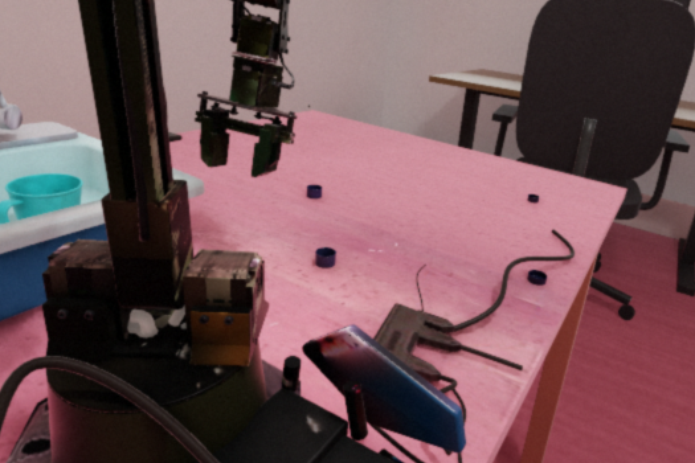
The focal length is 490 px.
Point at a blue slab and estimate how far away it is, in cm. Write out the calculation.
Pixel: (351, 352)
Edge pixels: (305, 343), (437, 447)
Apparent size = √((437 − 305)² + (447 − 343)²) = 168 px
Real size ≈ 10.0 cm
Depth = focal length × real size / apparent size = 490 × 10.0 / 168 = 29.2 cm
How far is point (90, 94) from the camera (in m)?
1.694
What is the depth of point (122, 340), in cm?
25.6
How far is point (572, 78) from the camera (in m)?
1.499
